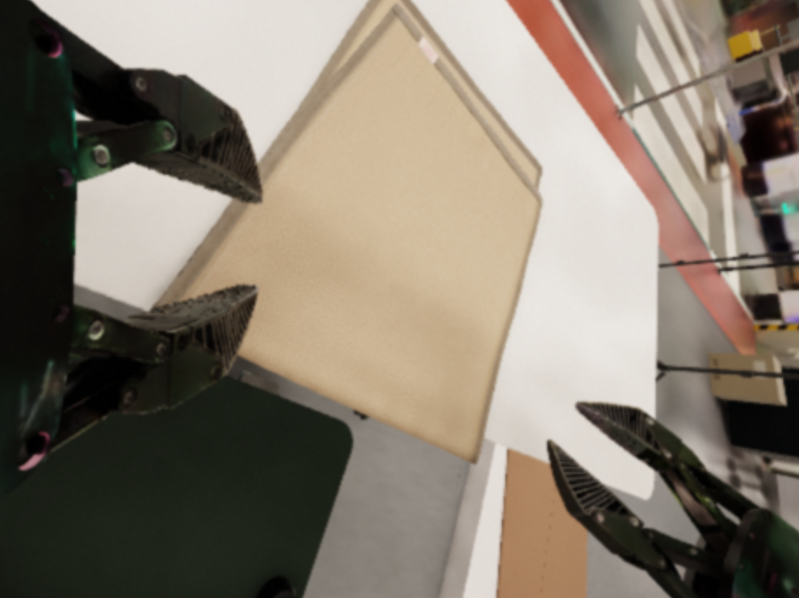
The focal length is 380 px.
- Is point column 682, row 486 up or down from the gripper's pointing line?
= down
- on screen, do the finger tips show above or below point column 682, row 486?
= above
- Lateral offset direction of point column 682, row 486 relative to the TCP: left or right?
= right
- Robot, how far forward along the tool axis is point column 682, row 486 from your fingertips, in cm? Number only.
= 12.8
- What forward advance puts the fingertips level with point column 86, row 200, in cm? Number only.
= 1.6
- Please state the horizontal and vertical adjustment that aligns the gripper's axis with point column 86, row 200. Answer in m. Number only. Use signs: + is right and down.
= -0.110, -0.026
